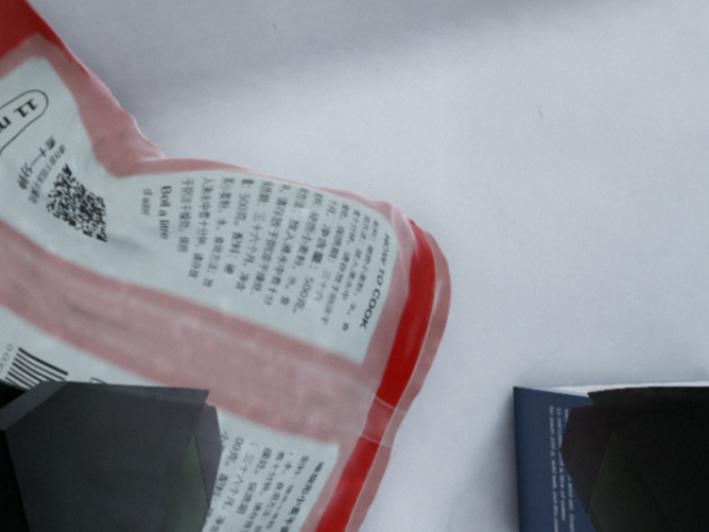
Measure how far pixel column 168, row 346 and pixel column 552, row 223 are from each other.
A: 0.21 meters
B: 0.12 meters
A
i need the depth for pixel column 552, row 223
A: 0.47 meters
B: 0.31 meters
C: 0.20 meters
B
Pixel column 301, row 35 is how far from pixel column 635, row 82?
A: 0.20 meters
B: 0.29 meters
A
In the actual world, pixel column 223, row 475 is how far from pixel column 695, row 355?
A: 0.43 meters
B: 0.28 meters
B
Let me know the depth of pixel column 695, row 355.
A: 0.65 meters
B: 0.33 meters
B
